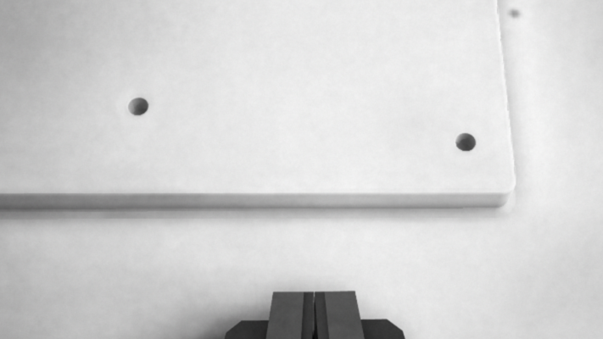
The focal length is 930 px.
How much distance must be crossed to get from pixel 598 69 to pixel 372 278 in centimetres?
6.5

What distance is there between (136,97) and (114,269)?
33 mm

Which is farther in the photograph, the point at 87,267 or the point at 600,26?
the point at 600,26

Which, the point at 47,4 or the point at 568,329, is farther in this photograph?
the point at 47,4

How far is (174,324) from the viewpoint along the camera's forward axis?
166 mm

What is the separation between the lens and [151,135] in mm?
173

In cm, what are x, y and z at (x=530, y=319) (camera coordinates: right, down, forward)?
(4.1, 2.7, 16.6)

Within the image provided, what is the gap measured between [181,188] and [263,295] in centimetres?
2.4

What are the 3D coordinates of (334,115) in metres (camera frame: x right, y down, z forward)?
(0.006, -0.010, 0.175)

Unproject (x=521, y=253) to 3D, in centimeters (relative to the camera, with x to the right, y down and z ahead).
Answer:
(4.1, 1.6, 17.1)

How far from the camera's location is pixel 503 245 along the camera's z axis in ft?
0.564

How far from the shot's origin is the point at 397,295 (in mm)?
168

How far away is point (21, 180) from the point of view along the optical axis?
170 mm

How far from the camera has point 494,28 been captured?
0.183 metres

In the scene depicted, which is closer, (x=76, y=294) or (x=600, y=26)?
(x=76, y=294)

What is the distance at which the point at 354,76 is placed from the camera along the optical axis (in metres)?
0.179

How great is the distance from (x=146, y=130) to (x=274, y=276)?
0.036m

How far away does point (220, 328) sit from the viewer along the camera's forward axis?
0.543ft

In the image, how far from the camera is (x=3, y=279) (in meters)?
0.170

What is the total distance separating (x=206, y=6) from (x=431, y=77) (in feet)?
0.154

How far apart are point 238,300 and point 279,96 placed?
39 mm
